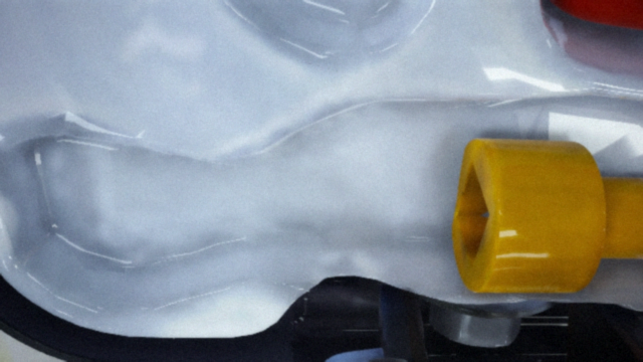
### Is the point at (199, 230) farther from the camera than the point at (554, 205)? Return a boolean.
true

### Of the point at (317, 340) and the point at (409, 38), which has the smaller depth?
the point at (409, 38)

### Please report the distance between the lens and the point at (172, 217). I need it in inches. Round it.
6 inches

